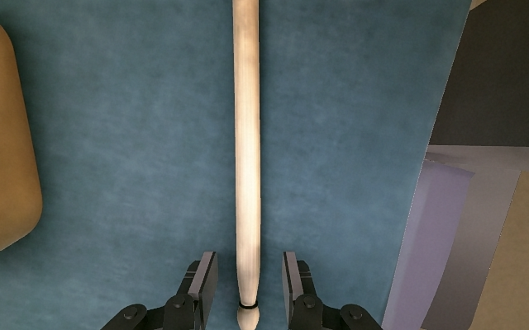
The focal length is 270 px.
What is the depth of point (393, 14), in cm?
16.6
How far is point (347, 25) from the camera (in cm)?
16.7
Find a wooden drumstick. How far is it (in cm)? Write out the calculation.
Location: (245, 226)
Edge pixels: (235, 165), (260, 164)
Span in the image = sqrt((260 - 235)^2 + (165 - 164)^2) = 25 px
Actual span: about 1.5 cm
Distance from the camera = focal length * actual span / span in the image = 270 * 1.5 / 25 = 16.2 cm
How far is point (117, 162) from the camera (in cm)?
17.5
